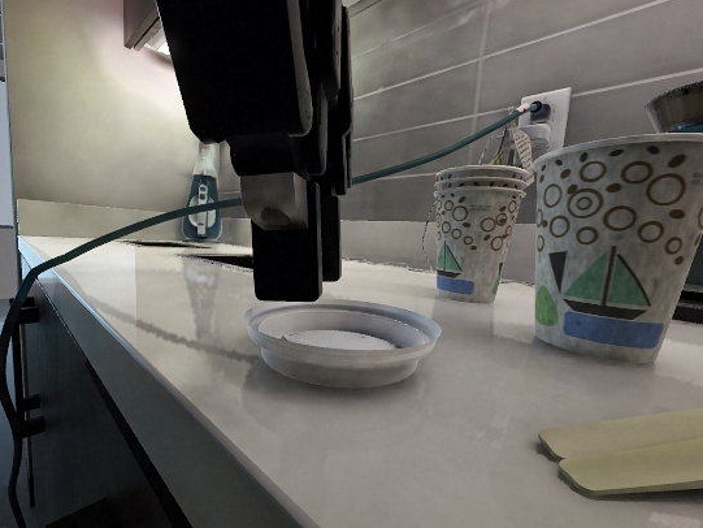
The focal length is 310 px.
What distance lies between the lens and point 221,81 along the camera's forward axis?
0.217ft

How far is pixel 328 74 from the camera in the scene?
90mm

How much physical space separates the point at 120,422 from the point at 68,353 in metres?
0.198

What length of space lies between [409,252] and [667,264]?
53.8 cm

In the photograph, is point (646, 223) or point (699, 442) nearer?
point (699, 442)

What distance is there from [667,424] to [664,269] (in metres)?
0.103

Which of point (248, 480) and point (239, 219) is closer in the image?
point (248, 480)

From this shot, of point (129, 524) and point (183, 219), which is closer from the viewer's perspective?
point (129, 524)

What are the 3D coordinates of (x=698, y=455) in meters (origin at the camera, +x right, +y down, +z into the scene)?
(0.091, 0.051, 0.087)

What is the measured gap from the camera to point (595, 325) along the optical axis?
182mm

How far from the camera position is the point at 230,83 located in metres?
0.066

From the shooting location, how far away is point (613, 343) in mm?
179

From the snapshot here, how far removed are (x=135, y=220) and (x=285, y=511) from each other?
124.2 centimetres

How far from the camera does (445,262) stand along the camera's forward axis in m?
0.340

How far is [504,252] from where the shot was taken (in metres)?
0.330

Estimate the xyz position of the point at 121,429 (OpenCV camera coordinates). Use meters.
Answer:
(-0.120, 0.086, 0.152)

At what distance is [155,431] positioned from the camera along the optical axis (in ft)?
0.380
